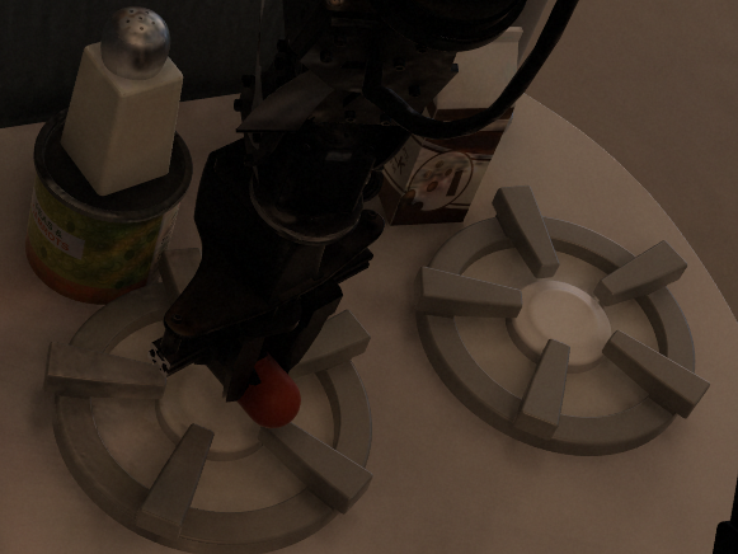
Seen from the camera, which is farther off, the silver-capped container located at (132, 101) or the spot at (191, 85)?

The spot at (191, 85) sits farther back.

Seen from the camera, which is farther off, the spot at (678, 264) or the spot at (308, 475)?

The spot at (678, 264) sits farther back.

Seen from the camera, which is farther off, the spot at (377, 20) or the spot at (417, 270)?

The spot at (417, 270) sits farther back.

Looking at this photo, what's the depth of the spot at (423, 527)? Measure in meters.

0.68 metres from the camera.

